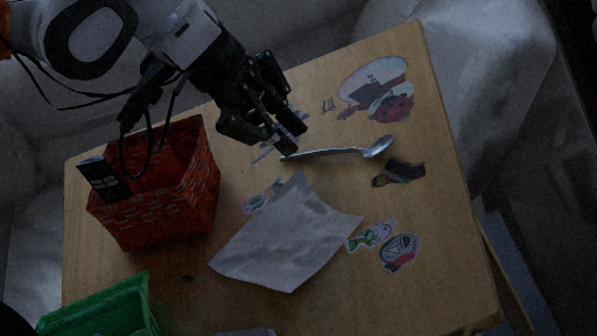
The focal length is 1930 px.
Prompt: How far into the scene is the steel spoon at (384, 142), counting from the camera in feet? Reply in plain English.
Response: Maybe 7.5 feet.

Prompt: I'd like the distance from the camera to the black remote at (112, 184). (in feet) Reply in plain English.
Response: Around 7.4 feet.

Prompt: I'd like the distance from the camera to the paper towel at (314, 238). (in feet) Reply in plain English.
Response: It's roughly 7.2 feet from the lens.

Prompt: depth of the spot at pixel (367, 112)
(in feet) Reply in plain English.
Response: About 7.7 feet from the camera.

Prompt: Farther one, the spot at pixel (440, 305) or the spot at pixel (156, 158)? Reply in plain English.
Response: I think the spot at pixel (156, 158).

Prompt: Report the depth value at the spot at pixel (34, 1). (in feet) Reply in plain English.
Response: The spot at pixel (34, 1) sits about 7.4 feet away.

